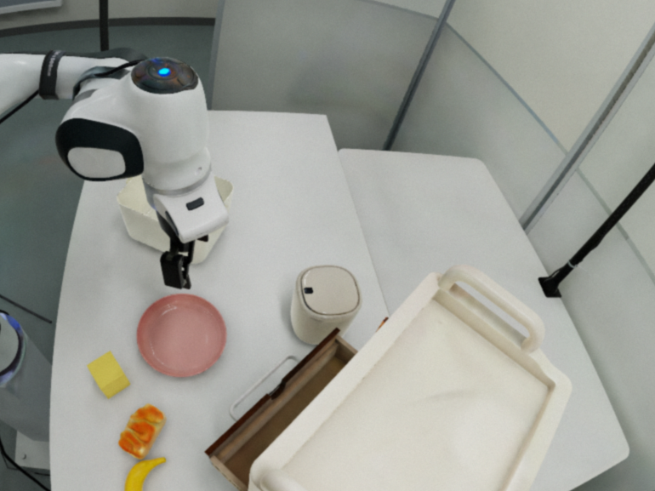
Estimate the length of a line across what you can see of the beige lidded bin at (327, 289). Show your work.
Physical span: about 14.9 cm
Edges: (291, 304), (361, 304)
Span in pixels = 361 - 291 = 70 px
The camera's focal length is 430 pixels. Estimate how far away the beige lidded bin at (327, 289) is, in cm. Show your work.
Depth = focal length * physical span / span in pixels = 430 * 14.9 / 70 = 91.5 cm
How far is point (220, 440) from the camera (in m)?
0.57
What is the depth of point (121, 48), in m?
0.41
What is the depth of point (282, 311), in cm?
96.0
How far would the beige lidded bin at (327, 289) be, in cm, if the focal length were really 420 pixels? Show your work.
Depth = focal length * physical span / span in pixels = 420 * 14.9 / 70 = 89.4 cm
